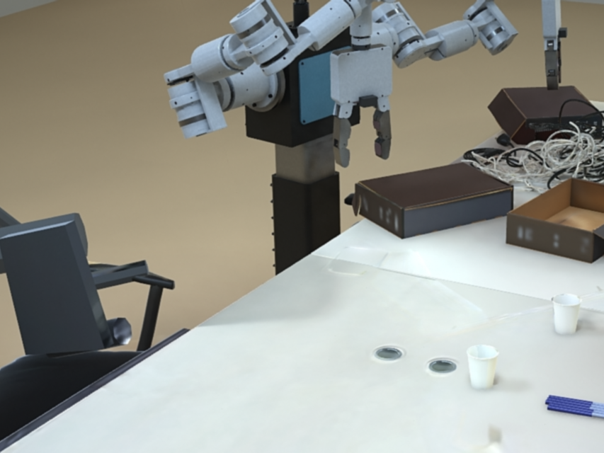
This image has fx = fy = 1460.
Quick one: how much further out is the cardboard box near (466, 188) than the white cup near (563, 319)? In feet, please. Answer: 2.2 ft.
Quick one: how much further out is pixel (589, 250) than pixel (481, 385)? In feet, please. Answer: 1.9 ft.
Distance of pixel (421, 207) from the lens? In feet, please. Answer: That's 11.9 ft.
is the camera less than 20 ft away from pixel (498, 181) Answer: yes
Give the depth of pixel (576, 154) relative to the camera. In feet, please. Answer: Approximately 13.2 ft.
